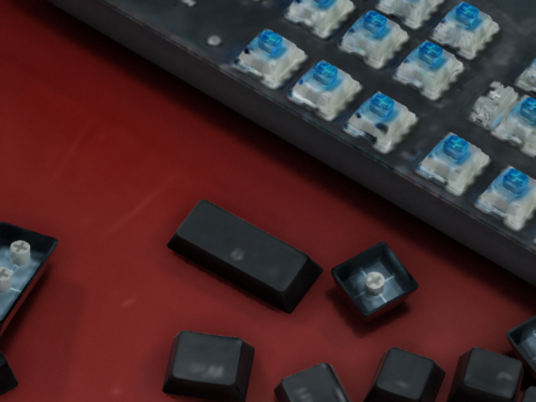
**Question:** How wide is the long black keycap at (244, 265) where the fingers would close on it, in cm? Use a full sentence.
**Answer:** The real-world width of the long black keycap at (244, 265) is close to 1.7 cm.

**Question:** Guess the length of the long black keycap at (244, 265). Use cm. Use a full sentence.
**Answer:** Along its longest axis, the long black keycap at (244, 265) measures 4.0 cm.

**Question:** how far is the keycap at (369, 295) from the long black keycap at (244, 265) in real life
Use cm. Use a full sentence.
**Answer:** The actual distance between the long black keycap at (244, 265) and the keycap at (369, 295) is close to 3.5 cm.

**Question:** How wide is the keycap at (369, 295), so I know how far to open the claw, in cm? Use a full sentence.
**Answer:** To grasp the keycap at (369, 295), the gripper must open about 1.9 cm.

